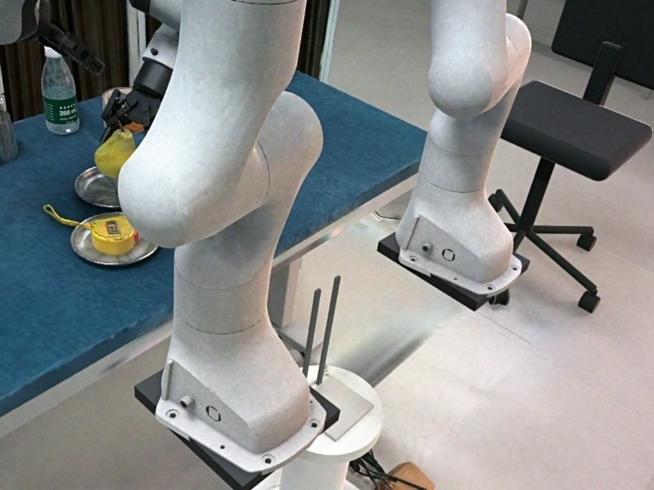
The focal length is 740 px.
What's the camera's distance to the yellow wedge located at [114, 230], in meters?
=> 1.17 m
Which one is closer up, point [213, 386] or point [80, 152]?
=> point [213, 386]
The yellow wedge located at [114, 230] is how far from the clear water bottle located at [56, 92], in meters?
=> 0.38 m
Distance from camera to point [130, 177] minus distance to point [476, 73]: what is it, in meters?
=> -0.31 m
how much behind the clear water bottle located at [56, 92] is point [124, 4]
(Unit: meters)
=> 0.44 m
